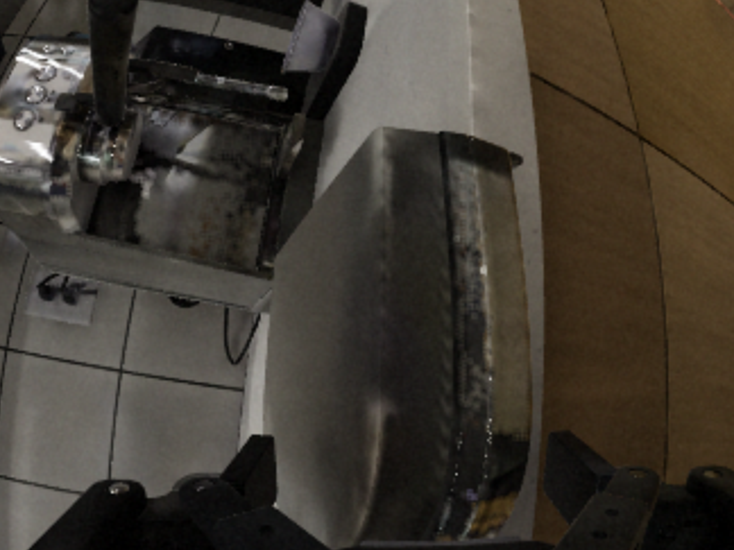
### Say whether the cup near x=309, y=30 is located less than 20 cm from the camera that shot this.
Nope.

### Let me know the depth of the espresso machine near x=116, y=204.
40.2 cm.

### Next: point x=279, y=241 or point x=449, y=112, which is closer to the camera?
Point x=449, y=112.

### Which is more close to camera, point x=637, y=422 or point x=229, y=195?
Point x=637, y=422.

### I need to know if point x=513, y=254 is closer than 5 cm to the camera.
Nope.

